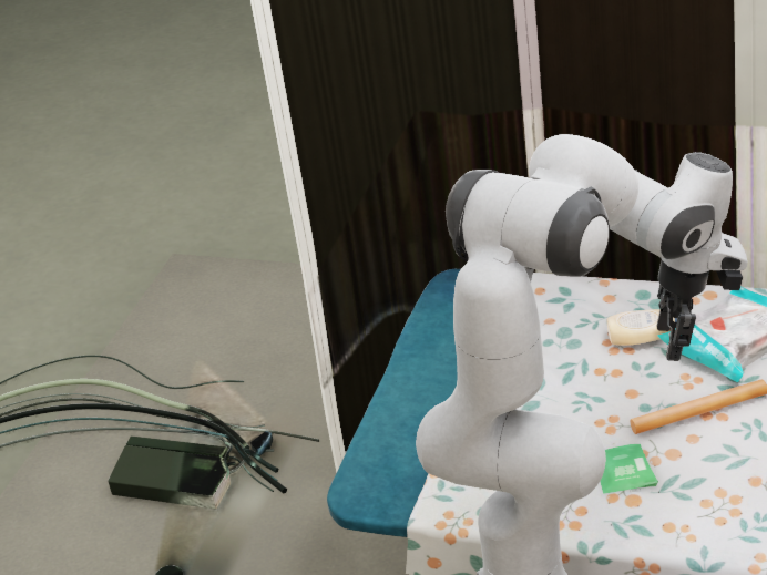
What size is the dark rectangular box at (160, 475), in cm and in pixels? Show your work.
Actual size ≈ 29.2 cm
Opposite edges: (113, 469), (230, 484)
Apparent size = √((230 - 113)² + (484 - 469)²) = 118 px
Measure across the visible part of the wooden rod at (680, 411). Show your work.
Actual size ≈ 24.6 cm
Opposite edges: (630, 427), (766, 385)
Apparent size = √((766 - 630)² + (427 - 385)²) = 142 px
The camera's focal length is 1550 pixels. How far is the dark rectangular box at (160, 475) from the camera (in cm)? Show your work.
Distance = focal length × actual size / apparent size = 1550 × 29.2 / 118 = 383.6 cm
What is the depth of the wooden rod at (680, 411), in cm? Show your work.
Distance = focal length × actual size / apparent size = 1550 × 24.6 / 142 = 268.5 cm
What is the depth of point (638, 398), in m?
2.65
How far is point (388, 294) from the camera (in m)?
3.37
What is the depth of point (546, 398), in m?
2.67
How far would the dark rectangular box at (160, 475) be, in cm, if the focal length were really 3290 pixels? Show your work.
Distance = focal length × actual size / apparent size = 3290 × 29.2 / 118 = 814.1 cm
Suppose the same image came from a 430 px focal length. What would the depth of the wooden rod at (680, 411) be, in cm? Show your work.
Distance = focal length × actual size / apparent size = 430 × 24.6 / 142 = 74.5 cm
